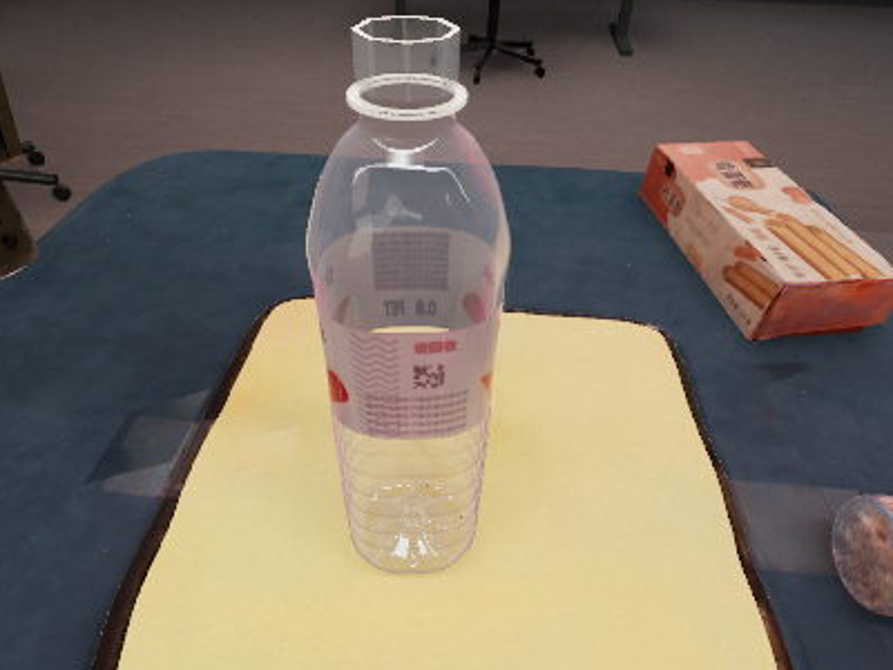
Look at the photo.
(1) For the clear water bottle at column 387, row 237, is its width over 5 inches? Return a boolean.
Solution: False
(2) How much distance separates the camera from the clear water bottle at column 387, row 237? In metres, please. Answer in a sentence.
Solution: The clear water bottle at column 387, row 237 sits 0.15 metres from the camera.
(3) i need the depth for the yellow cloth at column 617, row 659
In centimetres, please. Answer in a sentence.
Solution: From the lens, the yellow cloth at column 617, row 659 is about 25 centimetres away.
